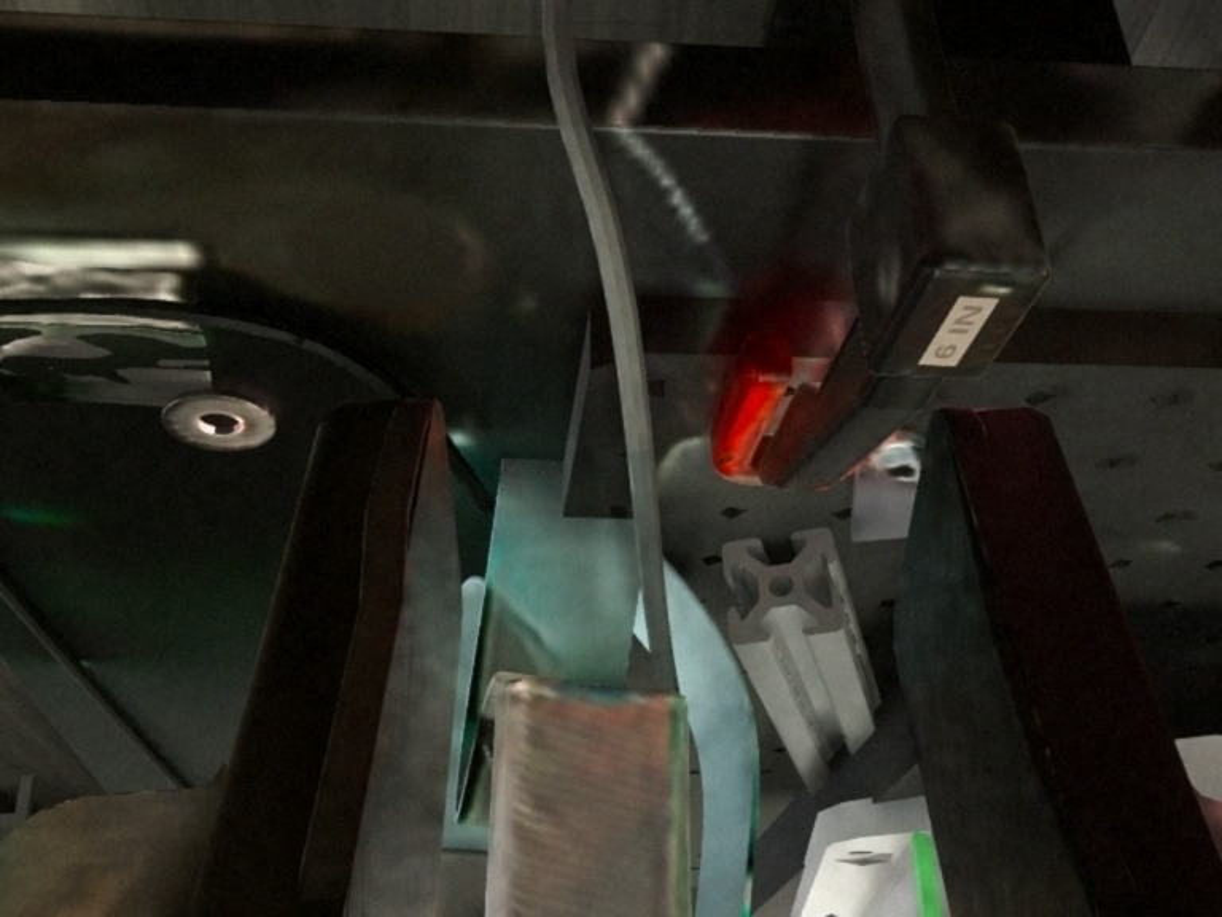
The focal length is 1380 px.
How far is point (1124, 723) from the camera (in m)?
0.063
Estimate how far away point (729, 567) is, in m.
0.315
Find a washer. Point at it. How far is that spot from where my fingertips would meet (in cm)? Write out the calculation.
Where the fingertips would meet: pixel (678, 510), depth ≈ 8.9 cm
Washer: pixel (239, 406), depth ≈ 27.8 cm
Forward = object depth - fingertip depth = 27.8 - 8.9 = 18.9 cm
Right of the fingertips ≈ -7.9 cm
Down from the fingertips ≈ -1.4 cm
Total distance = √(forward² + right² + down²) = √(18.9² + (-7.9)² + (-1.4)²) = 20.5 cm
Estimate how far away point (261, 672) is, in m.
0.065
